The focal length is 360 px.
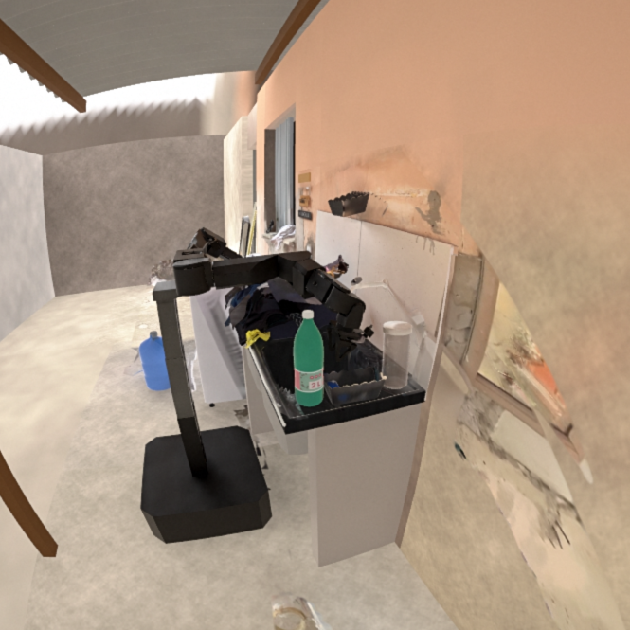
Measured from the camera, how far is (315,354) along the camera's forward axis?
0.993 metres

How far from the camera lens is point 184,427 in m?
1.444

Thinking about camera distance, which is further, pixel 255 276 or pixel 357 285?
pixel 357 285

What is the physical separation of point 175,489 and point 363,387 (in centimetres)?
107.1

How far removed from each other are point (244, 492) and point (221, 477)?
0.155 m

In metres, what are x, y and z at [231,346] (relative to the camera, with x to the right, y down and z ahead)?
(-0.577, 0.215, 2.408)

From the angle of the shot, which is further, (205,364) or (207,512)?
(205,364)

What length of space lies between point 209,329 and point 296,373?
4.759 ft

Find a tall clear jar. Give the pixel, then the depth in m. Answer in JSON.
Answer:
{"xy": [399, 365], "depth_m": 1.111}

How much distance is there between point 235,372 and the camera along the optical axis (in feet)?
8.127

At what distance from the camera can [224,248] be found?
1884mm

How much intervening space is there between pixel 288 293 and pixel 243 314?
0.215 metres

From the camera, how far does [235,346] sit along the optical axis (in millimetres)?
2416

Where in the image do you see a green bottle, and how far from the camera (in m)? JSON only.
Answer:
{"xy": [314, 351], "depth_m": 0.990}

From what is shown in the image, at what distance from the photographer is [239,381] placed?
2.506m

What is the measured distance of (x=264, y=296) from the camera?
155.5cm

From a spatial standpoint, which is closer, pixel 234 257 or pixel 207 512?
pixel 207 512

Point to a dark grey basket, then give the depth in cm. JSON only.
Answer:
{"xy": [369, 386], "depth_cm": 106.0}

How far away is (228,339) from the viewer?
7.834ft

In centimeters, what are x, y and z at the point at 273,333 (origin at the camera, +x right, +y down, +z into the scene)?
(-18.3, 7.9, 155.0)
